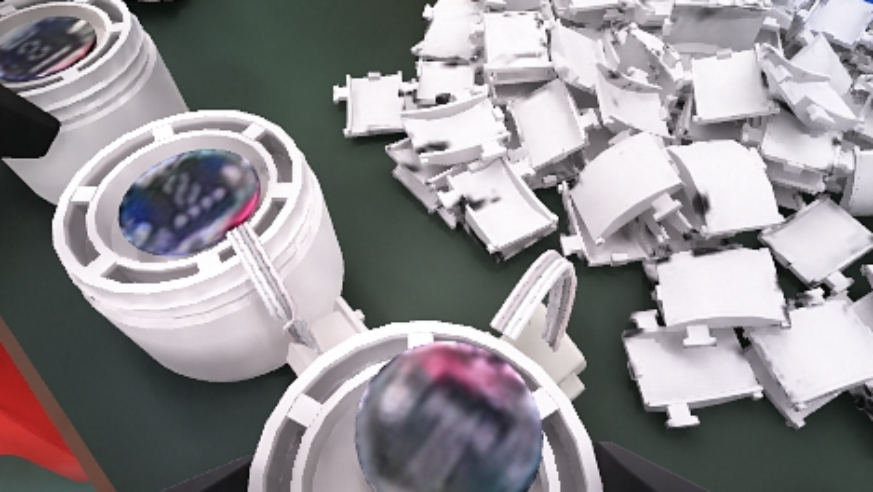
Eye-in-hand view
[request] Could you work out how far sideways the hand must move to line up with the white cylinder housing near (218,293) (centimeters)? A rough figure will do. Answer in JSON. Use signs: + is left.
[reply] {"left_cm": 4}
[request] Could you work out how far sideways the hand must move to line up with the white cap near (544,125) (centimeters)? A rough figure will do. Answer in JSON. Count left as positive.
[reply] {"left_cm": -3}
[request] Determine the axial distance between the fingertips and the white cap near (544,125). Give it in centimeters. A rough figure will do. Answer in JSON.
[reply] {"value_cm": 11}
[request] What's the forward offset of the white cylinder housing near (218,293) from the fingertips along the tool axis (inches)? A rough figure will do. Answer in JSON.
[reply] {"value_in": 1}
